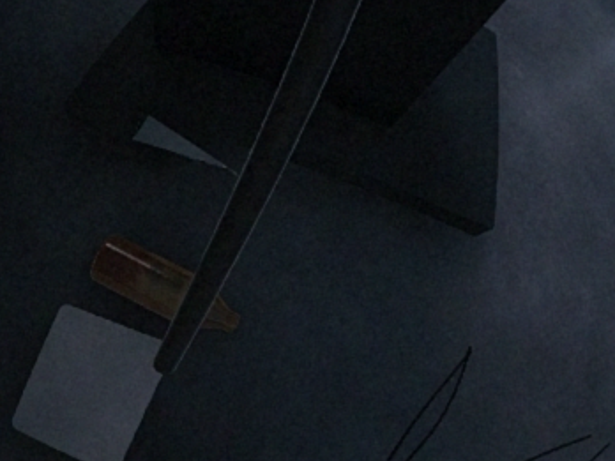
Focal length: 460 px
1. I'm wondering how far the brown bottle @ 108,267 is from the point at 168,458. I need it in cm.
roughly 27.9 centimeters
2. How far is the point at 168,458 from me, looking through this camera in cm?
Maybe 55.5 centimeters.
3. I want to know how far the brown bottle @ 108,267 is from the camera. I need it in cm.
Its depth is about 54.5 centimeters.
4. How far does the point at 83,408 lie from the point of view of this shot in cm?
Around 52.4 centimeters.
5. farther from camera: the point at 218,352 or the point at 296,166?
The point at 296,166 is the farther one.
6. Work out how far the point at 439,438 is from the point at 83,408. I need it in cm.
Approximately 55.4 centimeters.
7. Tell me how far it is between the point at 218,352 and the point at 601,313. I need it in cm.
approx 83.1 centimeters
